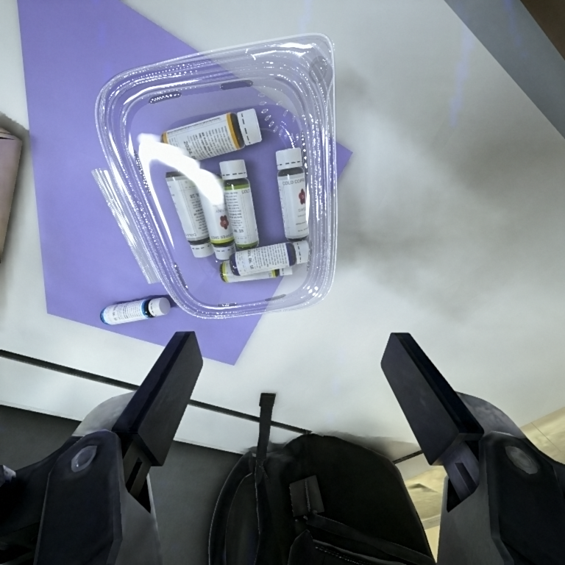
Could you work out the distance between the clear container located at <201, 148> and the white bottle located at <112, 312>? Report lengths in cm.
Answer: 22.8
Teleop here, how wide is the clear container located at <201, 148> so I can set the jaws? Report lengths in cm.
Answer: 16.5
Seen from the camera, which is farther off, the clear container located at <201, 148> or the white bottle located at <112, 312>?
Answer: white bottle
